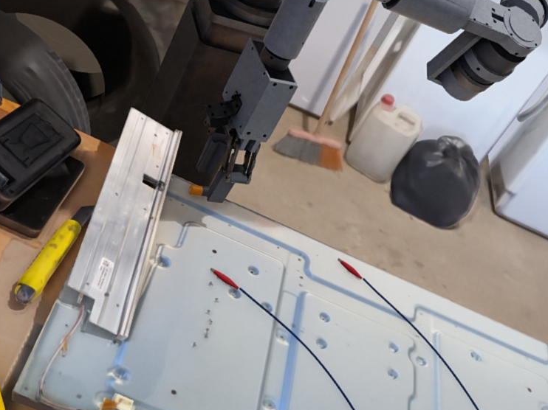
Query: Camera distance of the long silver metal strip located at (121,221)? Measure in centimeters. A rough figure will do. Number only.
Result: 108
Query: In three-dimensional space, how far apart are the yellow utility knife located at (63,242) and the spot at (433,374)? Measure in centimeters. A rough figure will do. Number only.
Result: 51
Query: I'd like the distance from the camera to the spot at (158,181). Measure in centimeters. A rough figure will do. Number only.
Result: 117
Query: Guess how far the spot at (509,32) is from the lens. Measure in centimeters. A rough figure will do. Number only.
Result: 110
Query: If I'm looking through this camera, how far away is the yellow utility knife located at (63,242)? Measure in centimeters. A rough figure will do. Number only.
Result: 106
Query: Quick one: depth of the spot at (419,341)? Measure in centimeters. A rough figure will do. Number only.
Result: 119
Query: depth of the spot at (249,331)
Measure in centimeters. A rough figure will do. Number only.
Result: 106
